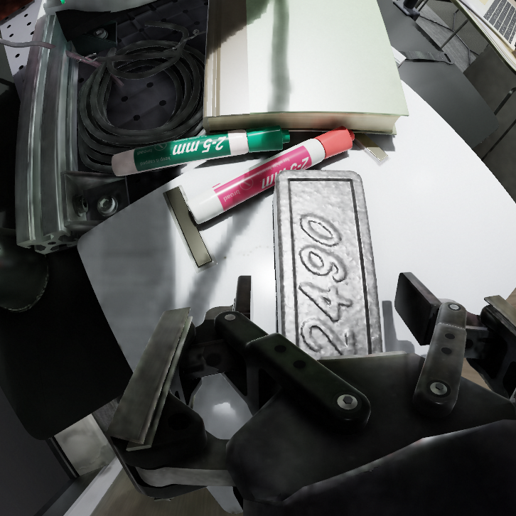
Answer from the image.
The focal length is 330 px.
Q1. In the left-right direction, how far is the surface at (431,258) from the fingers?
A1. right: 8 centimeters

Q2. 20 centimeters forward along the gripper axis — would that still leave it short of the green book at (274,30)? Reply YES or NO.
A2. NO

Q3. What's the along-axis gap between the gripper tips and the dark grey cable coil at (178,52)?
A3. approximately 12 centimeters

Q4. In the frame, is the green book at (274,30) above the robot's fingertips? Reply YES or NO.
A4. YES

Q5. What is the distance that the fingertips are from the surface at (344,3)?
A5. approximately 22 centimeters

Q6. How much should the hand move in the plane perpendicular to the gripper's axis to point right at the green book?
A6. left: 2 centimeters, up: 15 centimeters

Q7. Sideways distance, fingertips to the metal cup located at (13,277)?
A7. left: 21 centimeters

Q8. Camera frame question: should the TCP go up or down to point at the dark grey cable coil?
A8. up

